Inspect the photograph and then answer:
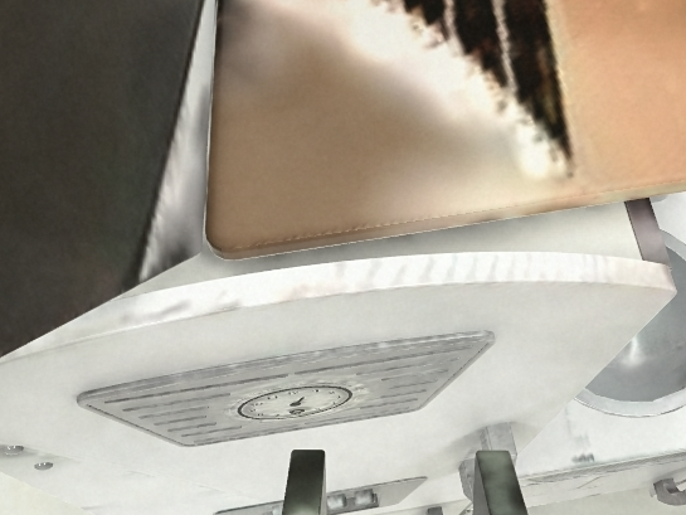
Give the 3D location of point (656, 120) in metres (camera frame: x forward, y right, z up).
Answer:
(0.294, 0.108, 0.047)

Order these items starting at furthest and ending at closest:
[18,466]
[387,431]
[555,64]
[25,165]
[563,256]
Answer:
1. [387,431]
2. [18,466]
3. [555,64]
4. [563,256]
5. [25,165]

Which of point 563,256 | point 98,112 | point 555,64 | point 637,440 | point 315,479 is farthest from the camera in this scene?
point 637,440

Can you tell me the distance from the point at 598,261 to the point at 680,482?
2.442ft

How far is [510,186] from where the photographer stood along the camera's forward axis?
0.929 feet

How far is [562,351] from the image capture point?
0.318 meters

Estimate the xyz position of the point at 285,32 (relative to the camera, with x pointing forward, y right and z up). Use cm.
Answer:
(30.9, -2.1, 8.1)

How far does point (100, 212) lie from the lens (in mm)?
216

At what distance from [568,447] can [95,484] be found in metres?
0.367

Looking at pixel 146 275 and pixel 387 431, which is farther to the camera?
pixel 387 431

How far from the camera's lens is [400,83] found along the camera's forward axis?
30.0cm

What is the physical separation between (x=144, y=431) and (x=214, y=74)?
13.1cm

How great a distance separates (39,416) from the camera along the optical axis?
0.938ft

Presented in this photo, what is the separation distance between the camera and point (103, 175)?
220 mm

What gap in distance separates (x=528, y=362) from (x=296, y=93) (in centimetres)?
13.2

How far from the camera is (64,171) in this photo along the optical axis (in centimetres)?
20.3

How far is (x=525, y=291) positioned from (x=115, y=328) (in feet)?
0.378

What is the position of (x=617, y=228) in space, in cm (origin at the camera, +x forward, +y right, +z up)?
(29.2, 9.4, 1.0)

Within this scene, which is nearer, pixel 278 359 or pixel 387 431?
pixel 278 359

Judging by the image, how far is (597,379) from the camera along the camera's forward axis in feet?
2.327

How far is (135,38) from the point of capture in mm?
247

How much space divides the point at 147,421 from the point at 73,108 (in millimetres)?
132

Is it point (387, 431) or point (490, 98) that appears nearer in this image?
point (490, 98)
